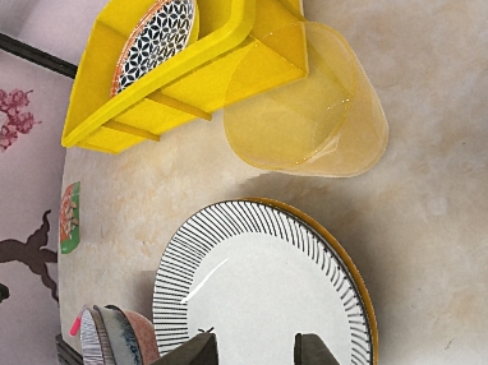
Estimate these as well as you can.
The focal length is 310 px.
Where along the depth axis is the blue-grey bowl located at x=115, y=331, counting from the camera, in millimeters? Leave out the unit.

223

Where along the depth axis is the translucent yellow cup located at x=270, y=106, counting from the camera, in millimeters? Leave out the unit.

211

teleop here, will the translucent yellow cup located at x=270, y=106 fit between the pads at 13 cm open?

Yep.

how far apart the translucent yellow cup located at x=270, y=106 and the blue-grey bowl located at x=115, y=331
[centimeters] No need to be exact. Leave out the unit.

25

